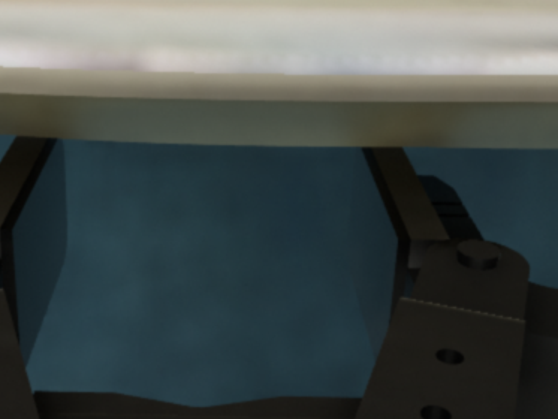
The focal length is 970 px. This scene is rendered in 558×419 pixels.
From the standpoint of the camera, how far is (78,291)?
0.680 feet

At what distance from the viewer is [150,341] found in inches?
8.11

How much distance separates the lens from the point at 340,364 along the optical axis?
0.208 m

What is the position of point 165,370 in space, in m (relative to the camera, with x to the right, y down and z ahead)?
(-0.024, 0.034, 0.205)

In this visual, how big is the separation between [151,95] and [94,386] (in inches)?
4.86

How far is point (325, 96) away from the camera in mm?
93

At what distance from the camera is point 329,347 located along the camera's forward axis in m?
0.209

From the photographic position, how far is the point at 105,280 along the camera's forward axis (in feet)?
0.683

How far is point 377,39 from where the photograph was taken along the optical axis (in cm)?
9.1

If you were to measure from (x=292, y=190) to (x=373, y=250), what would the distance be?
7.8cm

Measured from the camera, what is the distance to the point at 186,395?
8.04 inches

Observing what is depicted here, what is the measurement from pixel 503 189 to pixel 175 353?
0.268 feet

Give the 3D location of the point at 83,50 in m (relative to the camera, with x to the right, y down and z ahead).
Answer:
(-0.018, -0.015, 0.089)

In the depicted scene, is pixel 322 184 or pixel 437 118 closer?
pixel 437 118

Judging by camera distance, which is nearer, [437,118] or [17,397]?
[17,397]

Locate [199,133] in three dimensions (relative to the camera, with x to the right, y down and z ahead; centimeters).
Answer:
(-1.1, -1.1, 13.4)

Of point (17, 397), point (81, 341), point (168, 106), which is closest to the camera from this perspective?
point (17, 397)

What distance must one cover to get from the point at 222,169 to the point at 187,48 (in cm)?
12.6

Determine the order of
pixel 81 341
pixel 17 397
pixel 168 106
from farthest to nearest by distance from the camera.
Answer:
pixel 81 341 > pixel 168 106 > pixel 17 397

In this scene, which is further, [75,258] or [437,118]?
[75,258]

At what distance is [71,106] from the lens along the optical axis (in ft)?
0.399

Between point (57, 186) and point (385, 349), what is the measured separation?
78 millimetres

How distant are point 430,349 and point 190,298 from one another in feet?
0.412
